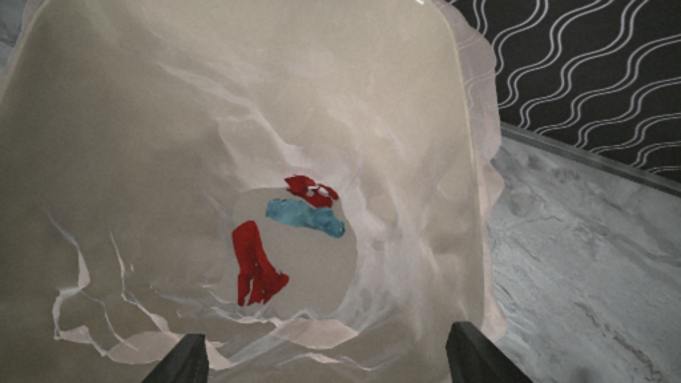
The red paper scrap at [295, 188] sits 0.369 meters from the camera.
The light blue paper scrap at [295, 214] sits 0.360 meters from the camera.
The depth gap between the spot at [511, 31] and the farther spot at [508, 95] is 0.079 meters.
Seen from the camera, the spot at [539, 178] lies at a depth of 0.433 meters.
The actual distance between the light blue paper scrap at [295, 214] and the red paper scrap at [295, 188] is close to 0.030 meters.
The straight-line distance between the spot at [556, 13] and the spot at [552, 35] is 0.025 meters.
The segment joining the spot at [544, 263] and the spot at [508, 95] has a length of 0.215 meters.
